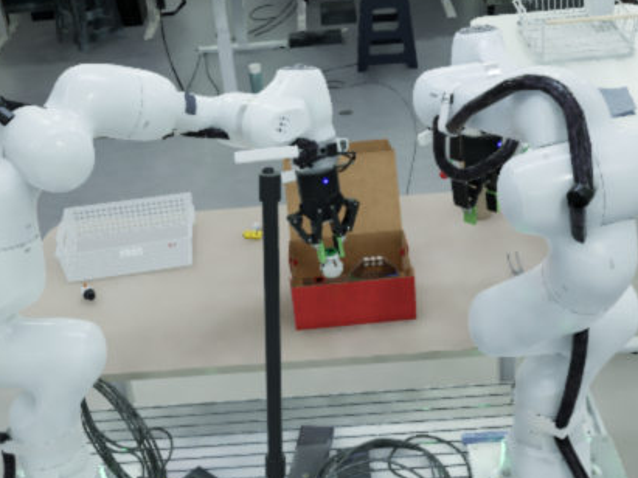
Prompt: distance between the black slab at (306, 447) and the white plastic basket at (135, 256), in feet?
Response: About 1.9 ft.

Prompt: Camera distance of the dish rack at (607, 44), in feet?
Response: About 9.9 ft.

Prompt: Distance of the black slab at (306, 447) from the lens, in feet?
Response: About 5.9 ft.

Prompt: Is it the white plastic basket at (135, 256) or the coil at (387, 441) that's closer to the camera?
Response: The coil.

Prompt: does the spot at pixel (360, 424) sit closer to the lens than the spot at pixel (536, 166) does
Response: No.

Prompt: Tell me the distance from the camera to the spot at pixel (547, 154). [feet]
Response: About 4.0 ft.

